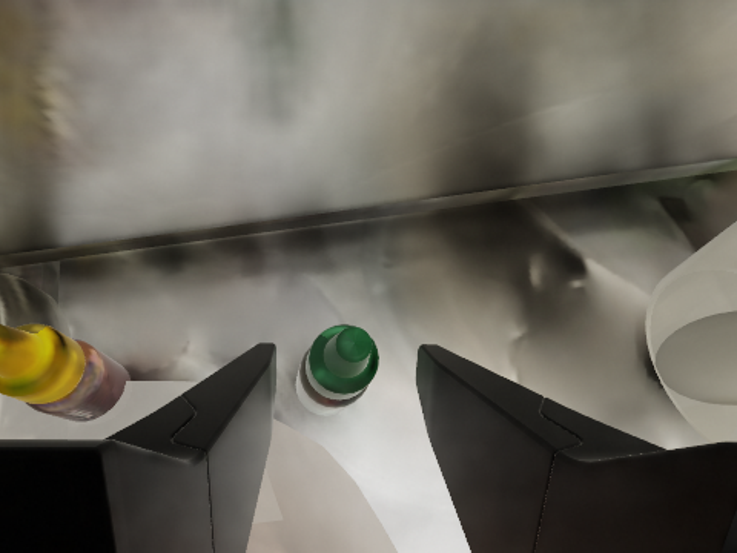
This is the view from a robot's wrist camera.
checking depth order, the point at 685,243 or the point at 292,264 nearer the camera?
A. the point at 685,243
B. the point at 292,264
B
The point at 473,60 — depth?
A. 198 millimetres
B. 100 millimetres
B
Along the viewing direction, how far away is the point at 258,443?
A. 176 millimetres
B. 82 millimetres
B
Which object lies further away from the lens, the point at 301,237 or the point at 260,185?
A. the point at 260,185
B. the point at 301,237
B
